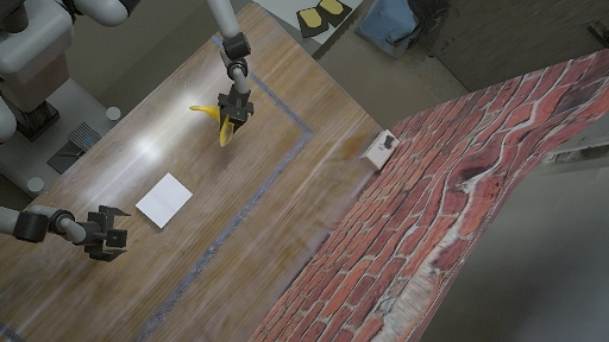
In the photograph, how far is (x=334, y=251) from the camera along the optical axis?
1.52 metres

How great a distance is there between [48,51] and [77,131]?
3.037 ft

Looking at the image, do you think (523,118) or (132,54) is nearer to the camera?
(523,118)

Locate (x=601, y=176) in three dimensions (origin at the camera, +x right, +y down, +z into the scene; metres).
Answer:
(1.199, 0.022, 2.001)

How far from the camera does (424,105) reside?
9.867 ft

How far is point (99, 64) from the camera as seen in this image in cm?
235.7

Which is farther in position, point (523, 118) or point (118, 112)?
point (118, 112)

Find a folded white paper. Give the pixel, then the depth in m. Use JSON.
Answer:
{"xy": [156, 203], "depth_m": 1.490}

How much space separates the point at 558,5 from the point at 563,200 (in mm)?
931

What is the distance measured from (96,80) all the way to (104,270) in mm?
1236

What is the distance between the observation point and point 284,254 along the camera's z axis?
1620 mm

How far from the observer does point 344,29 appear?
289.5 cm

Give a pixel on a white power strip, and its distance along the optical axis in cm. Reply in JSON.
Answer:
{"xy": [380, 145], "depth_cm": 176.9}

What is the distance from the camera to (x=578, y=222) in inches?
75.32

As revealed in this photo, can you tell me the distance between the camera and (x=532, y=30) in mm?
2505

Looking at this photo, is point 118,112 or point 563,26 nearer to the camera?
point 118,112

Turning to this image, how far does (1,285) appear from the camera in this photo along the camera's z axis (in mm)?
1321

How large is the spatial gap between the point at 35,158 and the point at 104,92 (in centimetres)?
49.0

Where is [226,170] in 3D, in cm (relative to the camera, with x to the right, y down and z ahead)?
(-25.1, -0.2, 159.9)
